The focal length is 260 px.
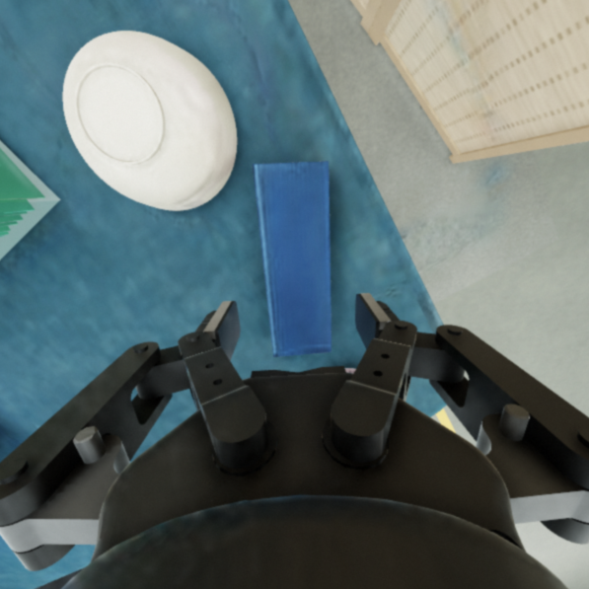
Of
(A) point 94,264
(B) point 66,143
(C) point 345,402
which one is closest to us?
(C) point 345,402

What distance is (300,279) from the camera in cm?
21.9

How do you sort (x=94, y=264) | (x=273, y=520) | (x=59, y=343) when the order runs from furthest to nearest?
(x=59, y=343), (x=94, y=264), (x=273, y=520)

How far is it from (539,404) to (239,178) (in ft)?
0.757

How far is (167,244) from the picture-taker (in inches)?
9.74

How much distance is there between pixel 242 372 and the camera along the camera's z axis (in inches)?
11.84

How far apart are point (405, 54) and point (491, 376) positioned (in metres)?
0.988

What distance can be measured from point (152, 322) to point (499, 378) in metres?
0.290

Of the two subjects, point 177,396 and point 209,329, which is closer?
point 209,329

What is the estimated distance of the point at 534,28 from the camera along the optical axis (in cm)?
43.7

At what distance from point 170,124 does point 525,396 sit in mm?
214

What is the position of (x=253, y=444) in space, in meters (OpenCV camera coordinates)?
(-0.009, 0.031, 0.055)

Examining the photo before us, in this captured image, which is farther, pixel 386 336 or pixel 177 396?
pixel 177 396

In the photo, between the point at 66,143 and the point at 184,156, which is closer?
the point at 184,156

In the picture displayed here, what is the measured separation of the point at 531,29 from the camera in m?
0.442

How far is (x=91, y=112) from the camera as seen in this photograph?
0.528ft

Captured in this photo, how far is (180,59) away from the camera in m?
0.166

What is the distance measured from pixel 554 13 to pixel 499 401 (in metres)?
0.660

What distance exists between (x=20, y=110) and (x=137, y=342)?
21.8cm

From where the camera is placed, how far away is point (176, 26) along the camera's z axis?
0.189 metres

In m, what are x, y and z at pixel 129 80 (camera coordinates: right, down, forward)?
(-0.096, -0.125, 0.155)

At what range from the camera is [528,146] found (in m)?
0.606

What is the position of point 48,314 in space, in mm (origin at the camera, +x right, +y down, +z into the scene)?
(-256, 20, 276)
